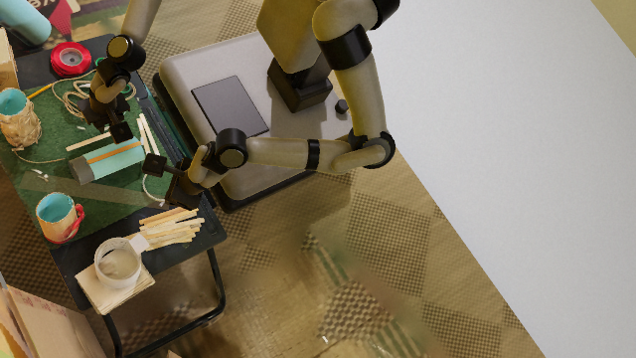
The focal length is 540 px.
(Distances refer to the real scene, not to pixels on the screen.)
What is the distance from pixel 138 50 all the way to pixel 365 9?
0.502 meters

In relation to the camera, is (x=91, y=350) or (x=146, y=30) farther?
(x=91, y=350)

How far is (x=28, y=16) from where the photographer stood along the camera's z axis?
60.04 inches

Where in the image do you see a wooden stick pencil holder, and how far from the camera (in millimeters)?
(61,207), 1203 millimeters

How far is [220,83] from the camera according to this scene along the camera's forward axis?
1557 mm

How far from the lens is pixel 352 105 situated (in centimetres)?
103.9

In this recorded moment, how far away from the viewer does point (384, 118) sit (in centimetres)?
106.5

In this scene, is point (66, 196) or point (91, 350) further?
point (91, 350)

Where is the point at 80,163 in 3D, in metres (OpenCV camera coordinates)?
(-0.546, -0.035, 1.243)

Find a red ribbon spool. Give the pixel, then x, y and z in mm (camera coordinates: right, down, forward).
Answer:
(66, 61), at (-655, -306, 1405)

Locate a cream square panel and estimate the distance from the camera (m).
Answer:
(91, 286), 1.181 m

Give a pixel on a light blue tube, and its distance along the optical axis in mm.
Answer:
(119, 153), 1284 mm

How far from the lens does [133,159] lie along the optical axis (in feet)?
4.291

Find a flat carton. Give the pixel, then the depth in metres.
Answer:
(63, 330), 1.081 metres

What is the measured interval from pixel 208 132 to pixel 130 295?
49.9 cm

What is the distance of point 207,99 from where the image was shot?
1521 millimetres

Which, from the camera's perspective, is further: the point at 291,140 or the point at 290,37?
the point at 290,37

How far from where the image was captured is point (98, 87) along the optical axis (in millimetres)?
1195

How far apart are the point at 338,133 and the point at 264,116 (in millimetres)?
229

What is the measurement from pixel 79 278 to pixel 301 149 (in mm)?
571

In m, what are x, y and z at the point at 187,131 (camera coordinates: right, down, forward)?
(-0.380, -0.137, 1.570)

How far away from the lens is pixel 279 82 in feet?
5.199
